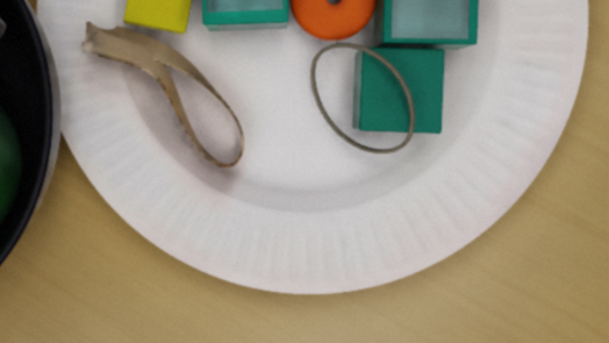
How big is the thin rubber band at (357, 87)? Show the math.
True size ~ 5.0 cm
Edge pixels: (336, 43), (390, 152)
Size in pixels = sqrt((390 - 336)**2 + (152 - 43)**2) = 122 px
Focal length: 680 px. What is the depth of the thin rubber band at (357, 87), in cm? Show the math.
Distance from the camera = focal length * true size / size in pixels = 680 * 5.0 / 122 = 27.9 cm
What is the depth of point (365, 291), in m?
0.30
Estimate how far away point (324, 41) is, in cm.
29.7
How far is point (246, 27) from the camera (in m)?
0.29
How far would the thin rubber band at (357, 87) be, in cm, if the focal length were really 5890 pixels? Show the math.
Distance from the camera = focal length * true size / size in pixels = 5890 * 5.0 / 122 = 241.4 cm
